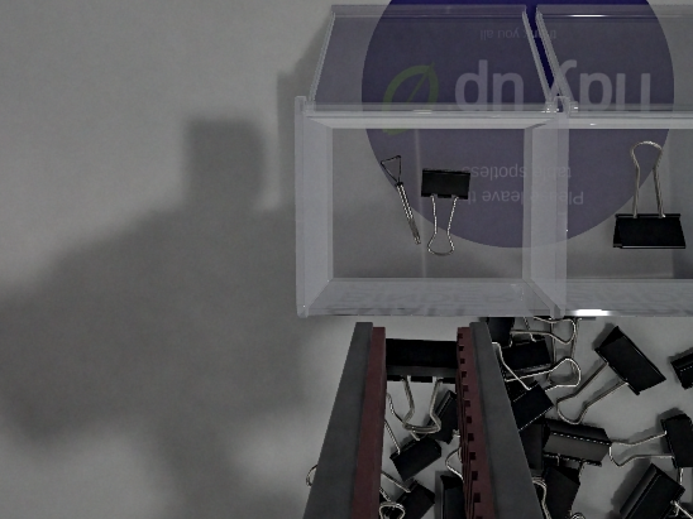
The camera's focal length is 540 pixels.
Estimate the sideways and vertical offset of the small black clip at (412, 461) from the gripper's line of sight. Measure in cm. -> left by 0.3 centimetres / down by 10.1 centimetres
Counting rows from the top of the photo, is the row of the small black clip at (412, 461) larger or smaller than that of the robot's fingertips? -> larger
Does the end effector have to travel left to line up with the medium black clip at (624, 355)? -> nope
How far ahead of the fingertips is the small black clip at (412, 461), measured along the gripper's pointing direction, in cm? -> 5.0 centimetres
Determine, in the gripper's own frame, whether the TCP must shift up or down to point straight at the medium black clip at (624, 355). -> down
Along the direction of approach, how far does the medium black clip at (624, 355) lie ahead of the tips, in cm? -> 6.5 centimetres
